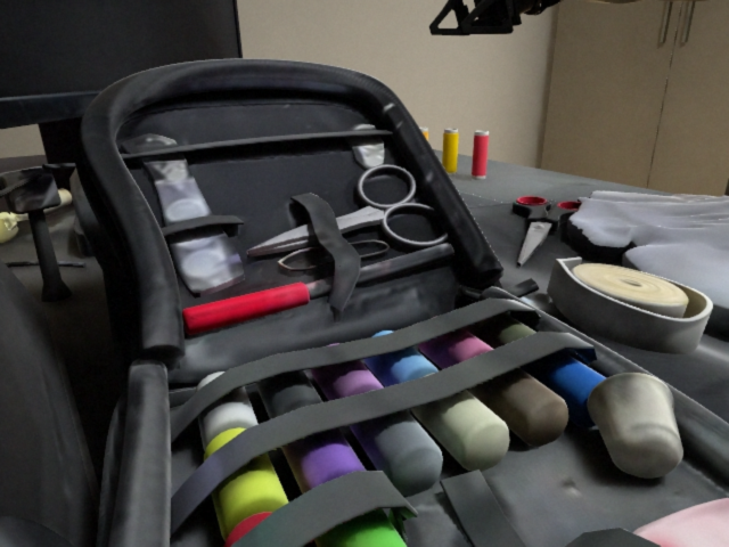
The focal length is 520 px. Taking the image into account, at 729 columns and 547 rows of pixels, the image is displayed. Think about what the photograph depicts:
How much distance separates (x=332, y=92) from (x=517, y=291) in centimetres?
12.3

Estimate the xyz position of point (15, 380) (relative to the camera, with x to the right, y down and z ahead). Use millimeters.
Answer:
(-98, 30, 147)

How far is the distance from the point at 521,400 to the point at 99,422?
0.172 meters

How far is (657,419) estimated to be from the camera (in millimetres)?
104

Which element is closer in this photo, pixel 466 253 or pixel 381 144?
pixel 466 253

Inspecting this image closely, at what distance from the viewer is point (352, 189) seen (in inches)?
8.14

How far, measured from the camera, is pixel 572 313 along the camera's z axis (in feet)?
0.694

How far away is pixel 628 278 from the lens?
0.222m

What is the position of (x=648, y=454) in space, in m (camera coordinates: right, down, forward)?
(0.055, 0.035, 0.102)

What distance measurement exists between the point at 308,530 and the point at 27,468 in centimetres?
7.4

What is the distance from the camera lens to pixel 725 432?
108 millimetres

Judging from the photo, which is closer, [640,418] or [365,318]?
[640,418]

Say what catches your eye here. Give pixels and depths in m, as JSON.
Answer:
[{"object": "silver thimble", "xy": [641, 416], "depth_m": 0.105}, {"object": "scissors", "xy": [547, 221], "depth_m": 0.411}, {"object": "cream roll", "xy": [670, 307], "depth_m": 0.198}]

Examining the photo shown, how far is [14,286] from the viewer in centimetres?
22.4

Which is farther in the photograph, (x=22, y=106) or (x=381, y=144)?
(x=22, y=106)

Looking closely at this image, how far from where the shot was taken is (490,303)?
0.148 m

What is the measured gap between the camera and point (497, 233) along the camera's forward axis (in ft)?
1.316

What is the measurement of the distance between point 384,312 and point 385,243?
2.9 cm
